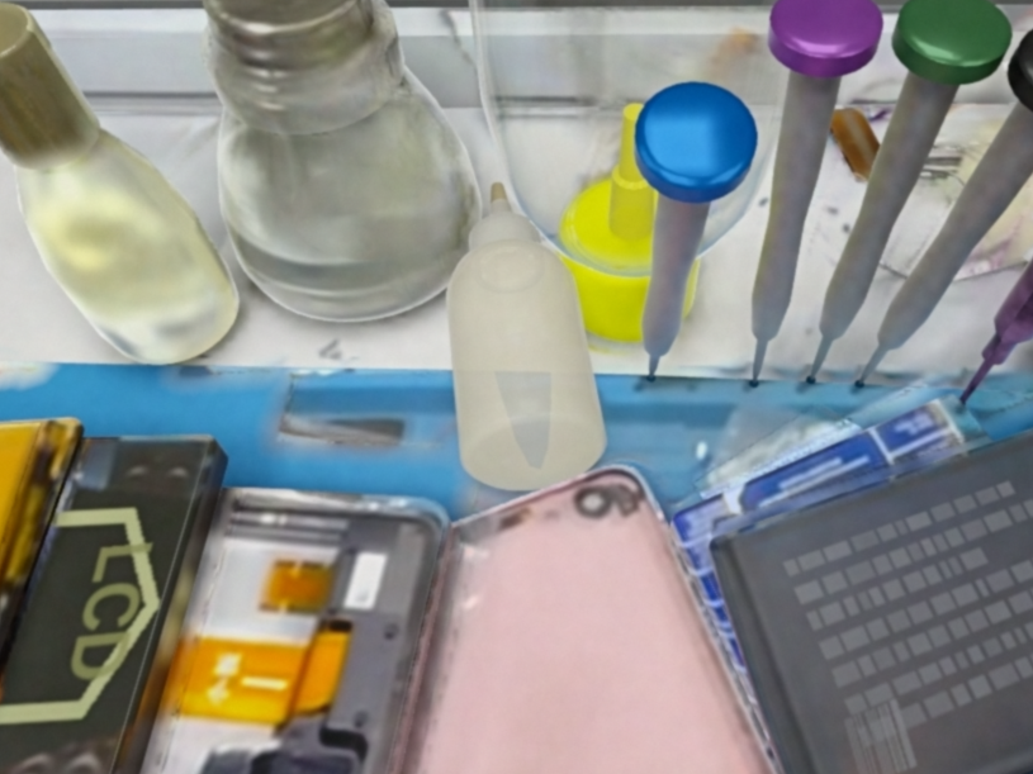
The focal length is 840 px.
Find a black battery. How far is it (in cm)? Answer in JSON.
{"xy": [865, 608], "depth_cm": 18.2}
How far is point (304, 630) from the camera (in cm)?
18.5
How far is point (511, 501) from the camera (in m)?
0.213
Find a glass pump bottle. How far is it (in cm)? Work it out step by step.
Pixel: (387, 223)
Opposite edges: (226, 229), (474, 174)
Apparent size = √((474 - 226)² + (229 - 174)²) = 254 px
Real size ≈ 7.0 cm
Depth = focal length × real size / apparent size = 840 × 7.0 / 254 = 23.1 cm
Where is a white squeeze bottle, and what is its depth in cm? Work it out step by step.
Pixel: (545, 351)
Opposite edges: (453, 377), (589, 350)
Apparent size = √((589 - 453)² + (377 - 350)²) = 139 px
Real size ≈ 3.5 cm
Depth = focal length × real size / apparent size = 840 × 3.5 / 139 = 21.2 cm
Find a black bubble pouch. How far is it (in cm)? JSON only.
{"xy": [50, 711], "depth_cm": 16.7}
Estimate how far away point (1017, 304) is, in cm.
19.9
